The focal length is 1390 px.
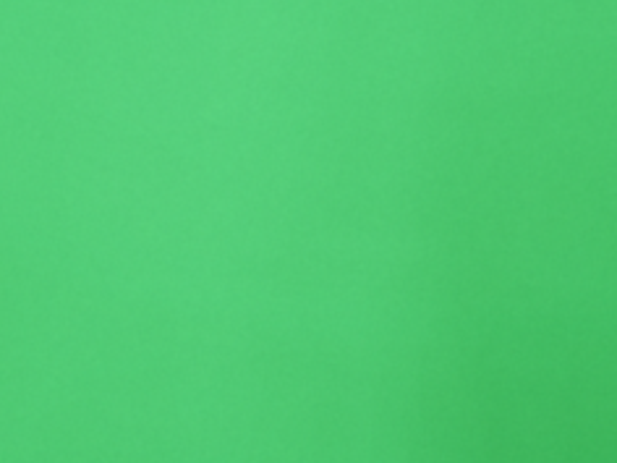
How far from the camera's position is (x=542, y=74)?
15.5cm

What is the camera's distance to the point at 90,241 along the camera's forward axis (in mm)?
155

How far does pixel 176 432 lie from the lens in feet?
0.51

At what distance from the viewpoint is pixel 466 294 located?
154mm

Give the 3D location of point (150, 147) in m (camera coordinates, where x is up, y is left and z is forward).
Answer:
(0.009, 0.018, 0.155)

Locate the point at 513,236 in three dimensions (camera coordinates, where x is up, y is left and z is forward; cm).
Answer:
(0.0, -2.2, 15.4)

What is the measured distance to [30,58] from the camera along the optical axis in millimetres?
156

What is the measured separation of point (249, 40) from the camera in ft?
0.51

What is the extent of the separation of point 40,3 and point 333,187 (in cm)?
3.9

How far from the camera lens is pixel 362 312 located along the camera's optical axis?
6.09 inches

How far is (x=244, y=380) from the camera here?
0.508 ft

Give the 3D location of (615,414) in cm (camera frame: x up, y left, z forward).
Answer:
(-1.9, -3.2, 15.4)

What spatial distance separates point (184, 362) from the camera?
0.508ft
